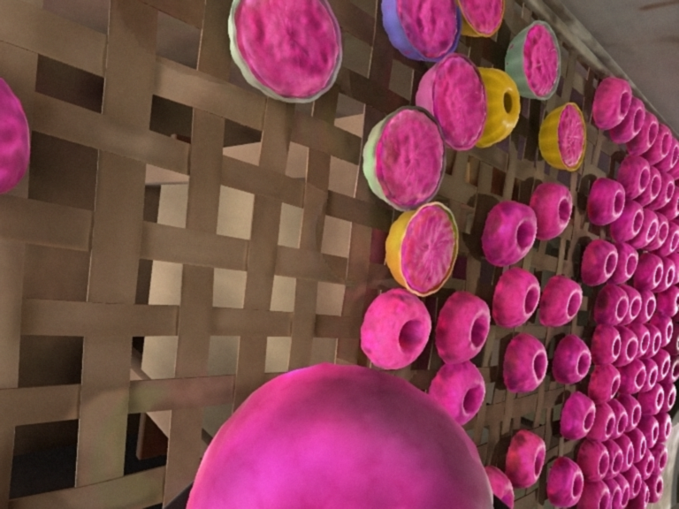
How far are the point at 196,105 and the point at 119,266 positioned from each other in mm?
89

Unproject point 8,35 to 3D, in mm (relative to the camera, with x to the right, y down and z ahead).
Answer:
(-133, -88, 187)

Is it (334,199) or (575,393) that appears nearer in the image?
(334,199)

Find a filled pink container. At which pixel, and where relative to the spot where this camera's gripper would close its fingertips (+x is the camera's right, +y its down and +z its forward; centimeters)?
(423, 99), offset (5.7, -15.7, 21.0)

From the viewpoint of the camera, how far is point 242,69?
232 mm

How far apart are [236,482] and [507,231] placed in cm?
35.6

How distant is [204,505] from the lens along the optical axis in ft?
0.25

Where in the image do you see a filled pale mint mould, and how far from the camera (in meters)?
[326, 5], 0.248 meters

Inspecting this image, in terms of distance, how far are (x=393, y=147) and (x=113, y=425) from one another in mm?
214

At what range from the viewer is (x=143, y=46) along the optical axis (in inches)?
8.63

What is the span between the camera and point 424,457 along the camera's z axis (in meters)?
0.07

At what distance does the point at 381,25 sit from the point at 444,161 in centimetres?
9.9

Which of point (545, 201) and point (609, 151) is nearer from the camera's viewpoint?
point (545, 201)

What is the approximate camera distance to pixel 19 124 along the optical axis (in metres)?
0.18

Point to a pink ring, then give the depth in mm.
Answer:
(512, 243), 391 mm

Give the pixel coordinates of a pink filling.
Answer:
(430, 224)

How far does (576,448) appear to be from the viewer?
615mm

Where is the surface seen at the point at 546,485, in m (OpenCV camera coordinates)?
(0.249, 0.278, 0.561)

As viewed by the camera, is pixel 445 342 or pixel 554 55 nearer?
pixel 445 342

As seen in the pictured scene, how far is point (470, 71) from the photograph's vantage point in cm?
32.9

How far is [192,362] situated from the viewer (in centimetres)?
24.8
